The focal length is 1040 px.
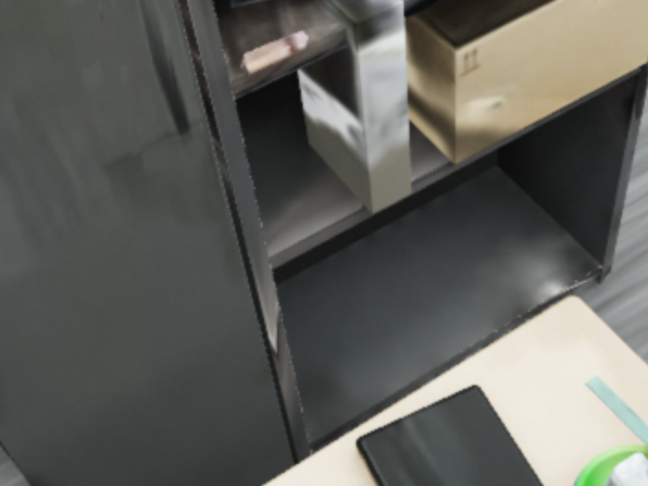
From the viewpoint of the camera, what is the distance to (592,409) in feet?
3.668

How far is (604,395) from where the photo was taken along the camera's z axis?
3.510 feet

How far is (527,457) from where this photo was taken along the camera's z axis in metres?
1.090

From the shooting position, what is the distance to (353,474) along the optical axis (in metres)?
1.099

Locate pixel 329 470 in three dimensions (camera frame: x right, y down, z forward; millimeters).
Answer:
(6, 241, 1104)

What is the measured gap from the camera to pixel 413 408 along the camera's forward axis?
3.745ft

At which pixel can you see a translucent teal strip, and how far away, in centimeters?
(621, 408), 105.9 centimeters

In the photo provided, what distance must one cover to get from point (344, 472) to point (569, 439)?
244 millimetres

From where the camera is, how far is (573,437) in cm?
109.9

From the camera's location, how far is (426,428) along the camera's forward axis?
1.091 meters

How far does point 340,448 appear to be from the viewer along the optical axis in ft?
3.672

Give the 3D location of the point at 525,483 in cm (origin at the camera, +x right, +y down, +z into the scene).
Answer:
(20.4, 24.3, 104.0)
